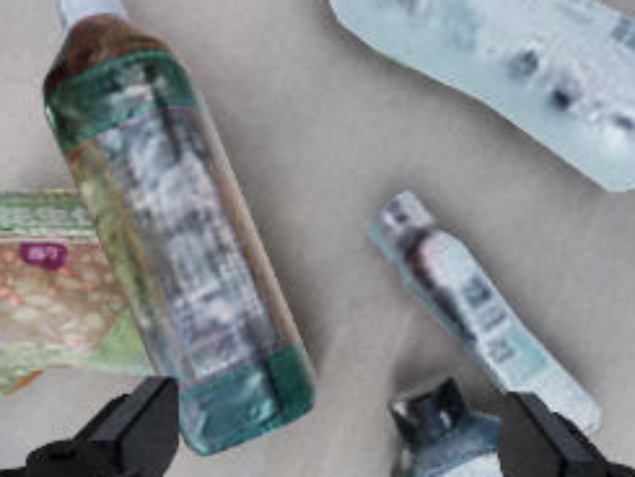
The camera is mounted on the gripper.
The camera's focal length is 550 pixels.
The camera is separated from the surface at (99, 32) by 24.6 cm.
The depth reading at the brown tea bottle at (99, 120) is 23.3 cm.
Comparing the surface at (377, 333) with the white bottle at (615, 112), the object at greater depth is the surface at (377, 333).
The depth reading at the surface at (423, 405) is 23.7 cm.
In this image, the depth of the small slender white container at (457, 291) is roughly 25.1 cm.
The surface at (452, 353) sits 27.5 cm from the camera.
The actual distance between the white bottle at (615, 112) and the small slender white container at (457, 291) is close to 9.6 cm.
